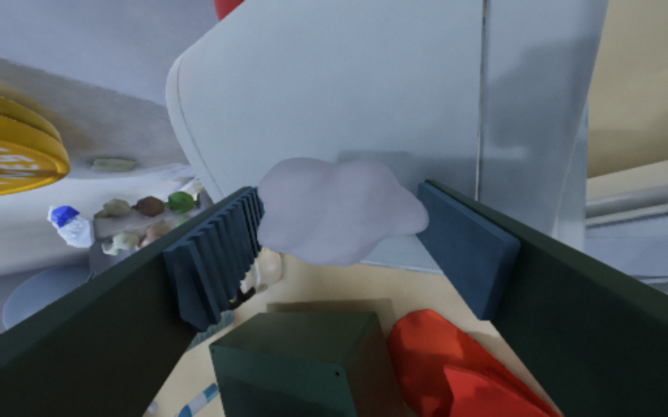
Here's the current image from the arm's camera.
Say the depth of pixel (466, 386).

371 mm

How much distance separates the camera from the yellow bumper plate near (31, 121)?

362 mm

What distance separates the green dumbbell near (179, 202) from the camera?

747 mm

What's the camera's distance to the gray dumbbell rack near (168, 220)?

743 mm

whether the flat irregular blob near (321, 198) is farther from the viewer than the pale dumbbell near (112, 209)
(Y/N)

N

